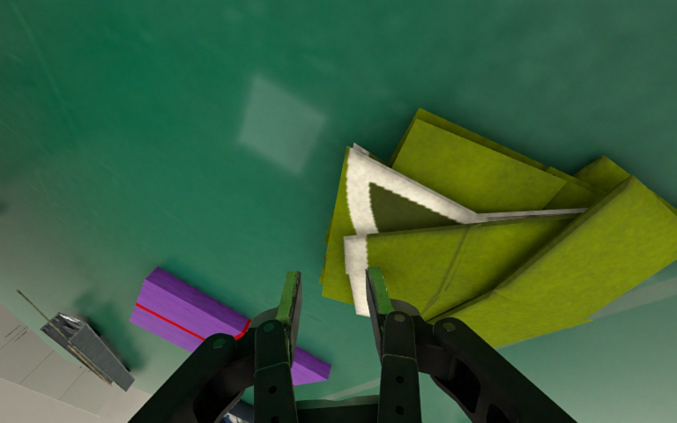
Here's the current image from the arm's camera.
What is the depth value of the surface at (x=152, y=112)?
Estimated at 7.1 inches.
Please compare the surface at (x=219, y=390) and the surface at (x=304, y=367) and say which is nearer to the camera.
Going with the surface at (x=219, y=390).
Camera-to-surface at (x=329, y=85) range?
Approximately 5.5 inches.
